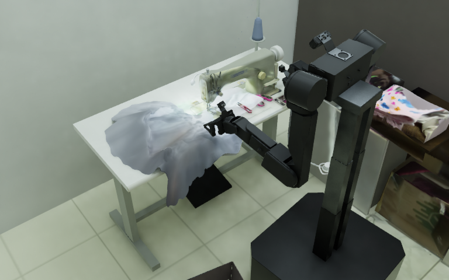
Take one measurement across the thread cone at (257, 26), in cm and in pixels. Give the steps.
Real span ≈ 13.2 cm
Edges: (257, 17), (257, 40)
Span in the image = 40 - 17 = 23 px
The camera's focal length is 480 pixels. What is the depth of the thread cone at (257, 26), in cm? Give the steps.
Distance from the camera = focal length * real span / span in the image = 480 * 13.2 / 23 = 275.5 cm
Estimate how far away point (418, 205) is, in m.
2.628
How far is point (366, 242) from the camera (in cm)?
244.7
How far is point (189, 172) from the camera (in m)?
2.148
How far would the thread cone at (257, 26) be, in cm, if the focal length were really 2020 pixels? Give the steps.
Distance from the camera = focal length * real span / span in the image = 2020 * 13.2 / 23 = 1159.3 cm
